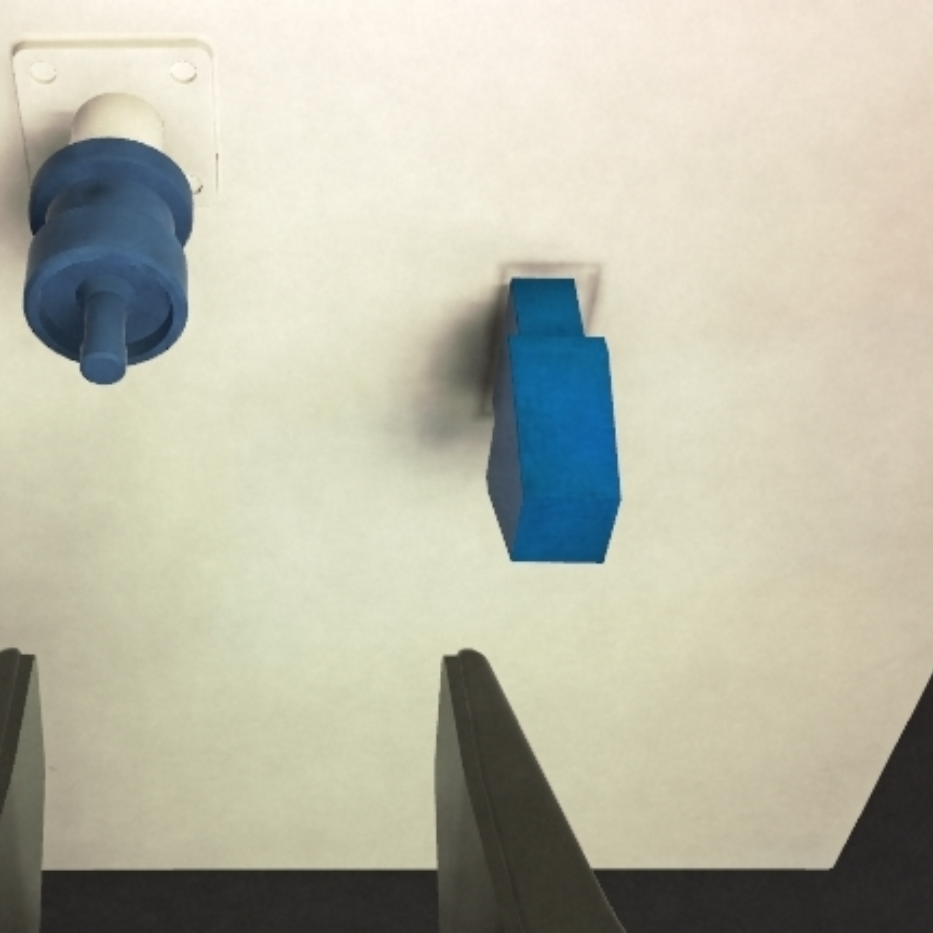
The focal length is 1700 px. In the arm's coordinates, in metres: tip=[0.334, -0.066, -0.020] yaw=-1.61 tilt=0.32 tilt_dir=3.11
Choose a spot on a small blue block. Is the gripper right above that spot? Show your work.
Small blue block: at (547, 383)
Spot straight below the gripper: (240, 208)
Error right in the image ≈ 0.028 m
Error up in the image ≈ -0.008 m
Image right, in the arm's axes = (cos(yaw), sin(yaw)) = (cos(-1.61), sin(-1.61)) = (-0.039, -0.999)
Image up, in the arm's axes = (-sin(yaw), cos(yaw)) = (0.999, -0.039)
Move = error right * image right + error up * image up = 0.028 * (-0.039, -0.999) + (-0.008) * (0.999, -0.039) = (-0.009, -0.028) m
Goal = tip + move = (0.334, -0.066) + (-0.009, -0.028) = (0.325, -0.094) m
Length of the move = sqrt((-0.009)^2 + (-0.028)^2) = 0.029 m
Lined up (within 0.02 m)? 0.029 >= 0.02, so no
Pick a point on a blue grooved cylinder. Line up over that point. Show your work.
Blue grooved cylinder: at (89, 251)
Spot straight below the gripper: (240, 208)
Error right in the image ≈ -0.012 m
Error up in the image ≈ 0.018 m (as if seen from straight overhead; perspective puts the point's pixel below the landing spot)
Image right, in the arm's axes = (cos(yaw), sin(yaw)) = (cos(-1.61), sin(-1.61)) = (-0.039, -0.999)
Image up, in the arm's axes = (-sin(yaw), cos(yaw)) = (0.999, -0.039)
Move = error right * image right + error up * image up = -0.012 * (-0.039, -0.999) + 0.018 * (0.999, -0.039) = (0.018, 0.011) m
Goal = tip + move = (0.334, -0.066) + (0.018, 0.011) = (0.352, -0.055) m
Length of the move = sqrt(0.018^2 + 0.011^2) = 0.021 m
Already lined up (within 0.02 m)? 0.021 >= 0.02, so no
